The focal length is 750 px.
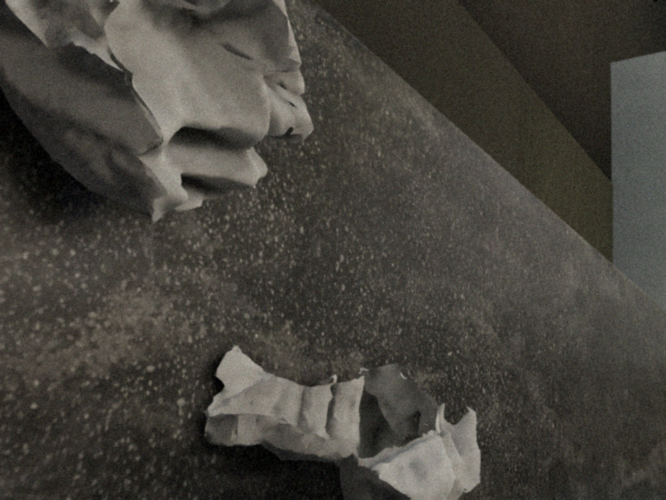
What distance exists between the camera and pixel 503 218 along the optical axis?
0.648 metres

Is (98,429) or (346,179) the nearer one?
(98,429)

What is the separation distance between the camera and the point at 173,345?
0.326m

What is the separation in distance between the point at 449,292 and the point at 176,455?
0.281m

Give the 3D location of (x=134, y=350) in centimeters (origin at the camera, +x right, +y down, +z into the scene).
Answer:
(-8.2, 4.1, 30.9)

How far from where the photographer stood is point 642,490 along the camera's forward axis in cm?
95.8

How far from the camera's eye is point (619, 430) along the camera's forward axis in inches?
35.22

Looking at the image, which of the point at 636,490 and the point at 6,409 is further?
the point at 636,490

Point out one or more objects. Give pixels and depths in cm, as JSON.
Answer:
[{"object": "crumpled white paper", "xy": [350, 425], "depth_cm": 39.1}]

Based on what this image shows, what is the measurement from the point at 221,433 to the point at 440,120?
0.320m

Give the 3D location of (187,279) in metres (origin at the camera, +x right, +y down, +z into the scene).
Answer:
(-0.065, 0.013, 0.337)

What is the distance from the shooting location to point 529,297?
68.4 cm

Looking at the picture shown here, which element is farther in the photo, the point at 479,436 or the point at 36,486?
the point at 479,436

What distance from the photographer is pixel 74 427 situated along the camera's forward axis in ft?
0.928

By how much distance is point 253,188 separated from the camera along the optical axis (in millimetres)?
379

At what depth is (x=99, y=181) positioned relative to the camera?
256mm

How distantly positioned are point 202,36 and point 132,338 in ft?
0.408

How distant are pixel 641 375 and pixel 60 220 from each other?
90.1 cm
